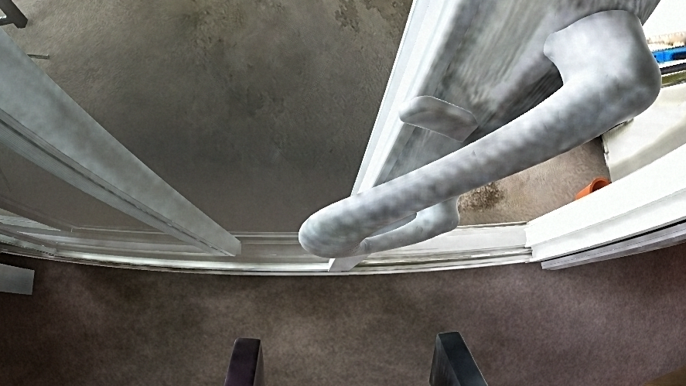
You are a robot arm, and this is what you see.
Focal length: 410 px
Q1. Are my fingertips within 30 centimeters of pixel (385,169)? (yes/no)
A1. yes

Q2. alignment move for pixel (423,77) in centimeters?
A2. right by 2.4 centimeters, then up by 8.6 centimeters

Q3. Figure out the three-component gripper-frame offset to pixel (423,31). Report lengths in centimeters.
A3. right by 2.3 centimeters, then up by 10.1 centimeters, then forward by 2.1 centimeters

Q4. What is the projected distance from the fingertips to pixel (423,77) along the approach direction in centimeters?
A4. about 2.2 centimeters

